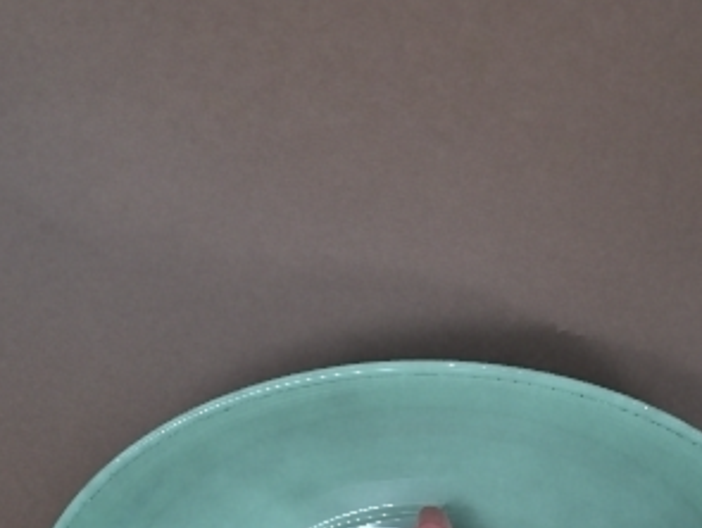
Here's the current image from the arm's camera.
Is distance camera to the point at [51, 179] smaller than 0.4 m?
yes
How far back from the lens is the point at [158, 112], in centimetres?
Looks like 17.7 cm.
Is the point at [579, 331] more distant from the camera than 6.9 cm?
yes
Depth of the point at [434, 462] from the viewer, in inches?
It's 6.7 in away.
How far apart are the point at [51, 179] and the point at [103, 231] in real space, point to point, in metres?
I'd say 0.020 m.
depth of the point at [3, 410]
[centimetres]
Depth: 18.8 cm.
